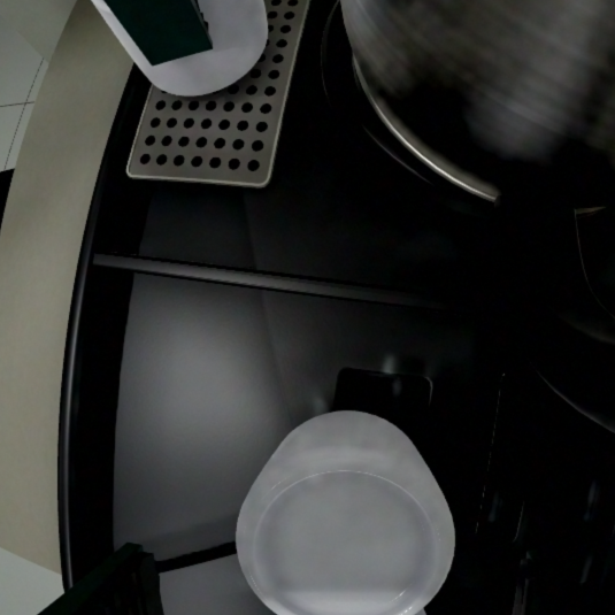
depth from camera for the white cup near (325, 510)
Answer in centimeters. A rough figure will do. 12 centimeters.
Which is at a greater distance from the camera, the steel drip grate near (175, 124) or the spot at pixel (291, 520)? The steel drip grate near (175, 124).
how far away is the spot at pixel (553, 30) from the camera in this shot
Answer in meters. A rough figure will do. 0.07 meters.
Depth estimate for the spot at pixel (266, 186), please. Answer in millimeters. 189 millimeters.
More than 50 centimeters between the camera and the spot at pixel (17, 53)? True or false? True.
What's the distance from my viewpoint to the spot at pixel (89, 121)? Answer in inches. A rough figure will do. 9 inches.
